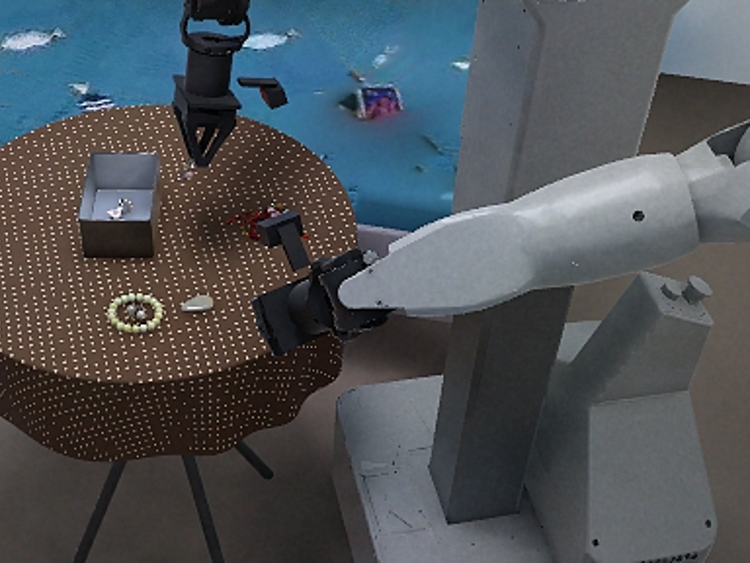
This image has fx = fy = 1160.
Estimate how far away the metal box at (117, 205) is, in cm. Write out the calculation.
Actual span ≈ 10.9 cm
Edge pixels: (80, 205), (160, 205)
Span in the image = 160 − 80 = 80 px
Depth = focal length × actual span ÷ span in the image = 1160 × 10.9 ÷ 80 = 158.1 cm
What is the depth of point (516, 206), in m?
1.074
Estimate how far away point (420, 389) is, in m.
2.054
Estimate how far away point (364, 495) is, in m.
1.881
